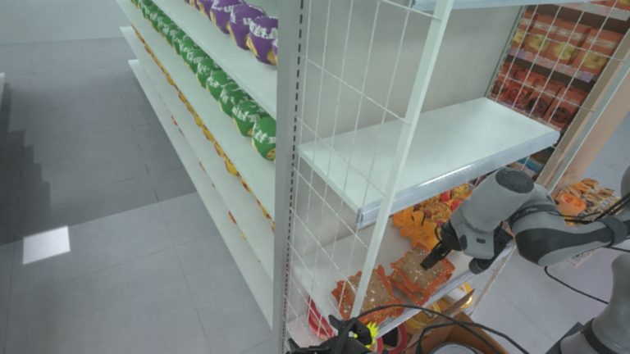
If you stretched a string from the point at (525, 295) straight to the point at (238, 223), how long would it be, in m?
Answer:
1.78 m
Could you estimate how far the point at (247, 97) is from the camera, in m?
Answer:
1.62 m
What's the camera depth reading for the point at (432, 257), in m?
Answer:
0.83 m
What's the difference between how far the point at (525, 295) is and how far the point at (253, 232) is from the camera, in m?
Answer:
0.48 m
